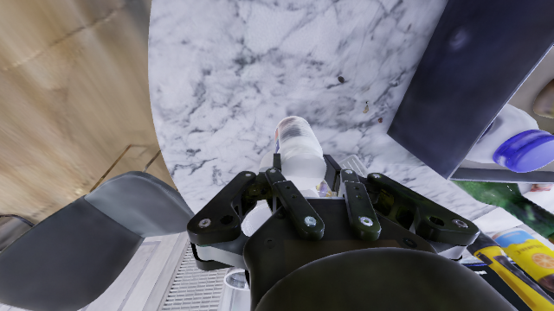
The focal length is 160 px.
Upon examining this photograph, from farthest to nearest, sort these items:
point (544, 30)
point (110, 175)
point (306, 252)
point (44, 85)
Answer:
1. point (110, 175)
2. point (44, 85)
3. point (544, 30)
4. point (306, 252)

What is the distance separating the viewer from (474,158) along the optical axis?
0.588 feet

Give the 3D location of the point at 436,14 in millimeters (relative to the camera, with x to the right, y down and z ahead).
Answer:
(193, -171, 195)

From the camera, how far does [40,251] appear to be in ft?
2.08

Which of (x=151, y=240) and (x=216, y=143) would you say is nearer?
(x=216, y=143)

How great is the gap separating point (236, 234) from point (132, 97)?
1.26 metres

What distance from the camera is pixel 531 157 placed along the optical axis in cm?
14.6

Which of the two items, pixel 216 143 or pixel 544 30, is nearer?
pixel 544 30

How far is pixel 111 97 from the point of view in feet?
3.11

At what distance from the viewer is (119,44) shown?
808 millimetres

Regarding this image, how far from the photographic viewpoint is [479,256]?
44.2cm

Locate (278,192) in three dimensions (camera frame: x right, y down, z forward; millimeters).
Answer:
(1, 22, 95)

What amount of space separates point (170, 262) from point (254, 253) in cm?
161.9

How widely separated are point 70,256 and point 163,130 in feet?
3.15

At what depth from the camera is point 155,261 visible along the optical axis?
4.127 ft

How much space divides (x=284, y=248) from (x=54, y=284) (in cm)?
118.1

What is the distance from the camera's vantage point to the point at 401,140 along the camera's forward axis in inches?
9.82
